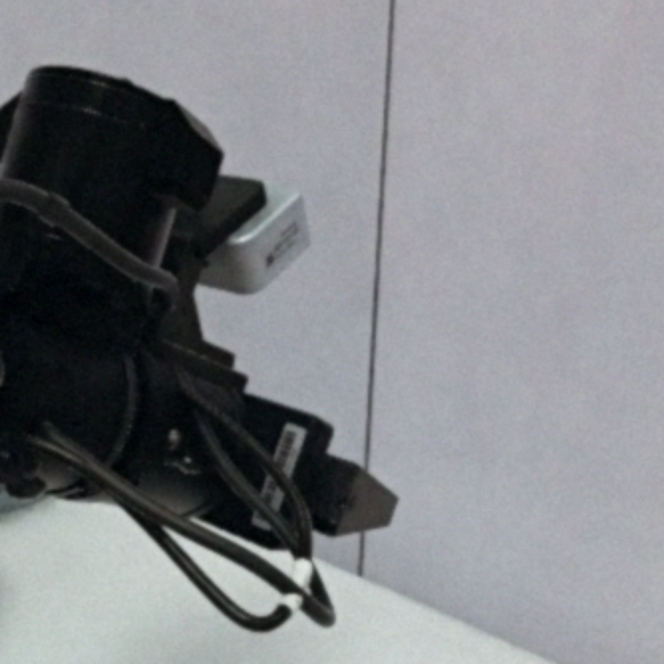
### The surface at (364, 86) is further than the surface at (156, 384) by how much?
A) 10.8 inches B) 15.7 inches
A)

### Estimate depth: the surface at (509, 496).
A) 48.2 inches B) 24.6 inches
B)

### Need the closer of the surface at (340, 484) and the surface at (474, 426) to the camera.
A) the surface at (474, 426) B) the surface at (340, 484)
B)

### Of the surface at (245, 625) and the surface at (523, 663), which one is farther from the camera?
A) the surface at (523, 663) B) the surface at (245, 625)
A)

